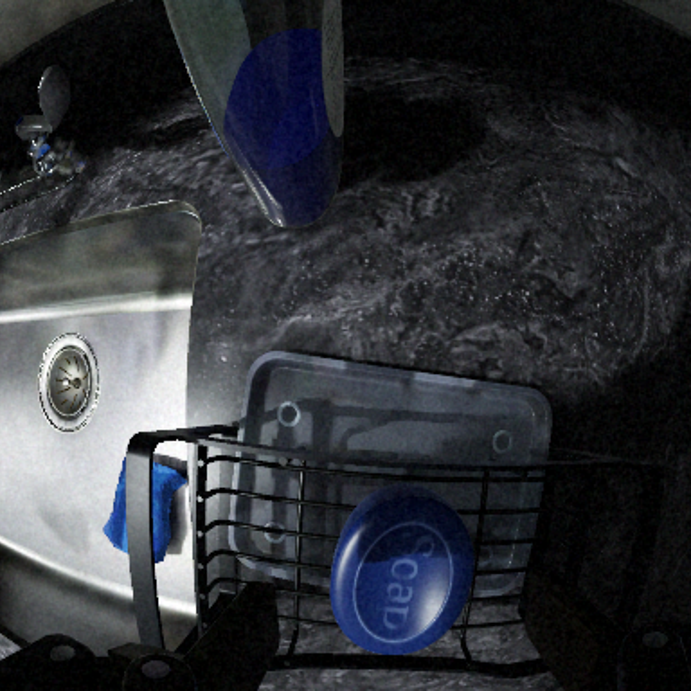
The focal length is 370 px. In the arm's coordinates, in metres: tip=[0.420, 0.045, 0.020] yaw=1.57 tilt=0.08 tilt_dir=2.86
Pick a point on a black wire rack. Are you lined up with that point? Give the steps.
Black wire rack: pixel (310, 423)
Where the gripper would land: (393, 549)
Offset right in the picture ~ -0.039 m
Offset up in the picture ~ 0.045 m
Picture right, in the arm's axes = (cos(yaw), sin(yaw)) = (cos(1.57), sin(1.57)) = (0.001, 1.000)
Picture up, in the arm's axes = (-sin(yaw), cos(yaw)) = (-1.000, 0.001)
Move = offset right * picture right + offset up * picture up = -0.039 * (0.001, 1.000) + 0.045 * (-1.000, 0.001) = (-0.045, -0.039) m
New position = tip + move = (0.420, 0.045) + (-0.045, -0.039) = (0.375, 0.006) m
Distance to move = sqrt((-0.045)**2 + (-0.039)**2) = 0.060 m
Lined up (within 0.02 m)? 0.060 >= 0.02, so no
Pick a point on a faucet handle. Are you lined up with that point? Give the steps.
Faucet handle: pixel (49, 101)
Where the gripper would land: (393, 549)
Offset right in the picture ~ -0.198 m
Offset up in the picture ~ 0.214 m
Picture right, in the arm's axes = (cos(yaw), sin(yaw)) = (cos(1.57), sin(1.57)) = (0.001, 1.000)
Picture up, in the arm's axes = (-sin(yaw), cos(yaw)) = (-1.000, 0.001)
Move = offset right * picture right + offset up * picture up = -0.198 * (0.001, 1.000) + 0.214 * (-1.000, 0.001) = (-0.214, -0.198) m
New position = tip + move = (0.420, 0.045) + (-0.214, -0.198) = (0.206, -0.153) m
Distance to move = sqrt((-0.214)**2 + (-0.198)**2) = 0.292 m
Lined up (within 0.02 m)? 0.292 >= 0.02, so no
